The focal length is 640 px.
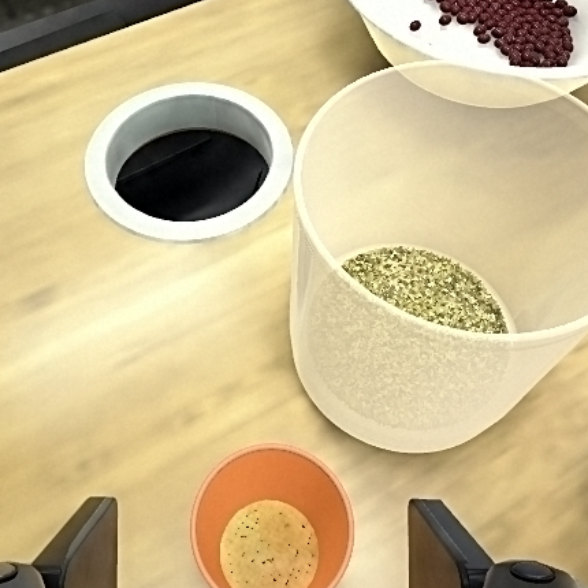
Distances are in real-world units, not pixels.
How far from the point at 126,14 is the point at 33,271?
4.302 feet

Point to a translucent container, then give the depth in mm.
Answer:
(570, 259), 199 mm

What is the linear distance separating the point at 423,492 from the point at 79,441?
0.388 ft

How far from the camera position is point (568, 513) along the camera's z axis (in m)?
0.22

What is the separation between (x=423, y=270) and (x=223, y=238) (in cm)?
8.2

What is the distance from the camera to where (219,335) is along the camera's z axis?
0.803 ft

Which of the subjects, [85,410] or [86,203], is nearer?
[85,410]

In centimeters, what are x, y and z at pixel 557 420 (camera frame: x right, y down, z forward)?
(9.3, 4.4, 23.4)

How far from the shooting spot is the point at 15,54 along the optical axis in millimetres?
1292

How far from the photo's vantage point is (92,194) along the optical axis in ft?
0.90

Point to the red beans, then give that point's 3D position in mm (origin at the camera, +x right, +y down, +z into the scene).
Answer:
[453, 2], at (82, -152, 335)

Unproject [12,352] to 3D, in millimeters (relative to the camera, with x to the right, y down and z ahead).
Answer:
(-106, 22, 238)

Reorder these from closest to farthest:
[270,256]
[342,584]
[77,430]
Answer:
[342,584] < [77,430] < [270,256]

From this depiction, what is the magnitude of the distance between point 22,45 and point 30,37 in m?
0.05

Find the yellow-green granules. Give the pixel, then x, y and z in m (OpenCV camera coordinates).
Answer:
[435,302], at (0.052, 0.003, 0.239)

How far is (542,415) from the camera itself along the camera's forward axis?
0.23 meters

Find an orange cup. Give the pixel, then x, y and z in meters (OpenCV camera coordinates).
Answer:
[259,469], at (-0.010, 0.050, 0.183)

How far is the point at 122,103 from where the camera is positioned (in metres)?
0.30

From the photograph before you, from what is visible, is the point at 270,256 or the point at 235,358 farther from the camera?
the point at 270,256

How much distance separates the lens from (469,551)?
0.10 meters

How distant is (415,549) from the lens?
128 mm
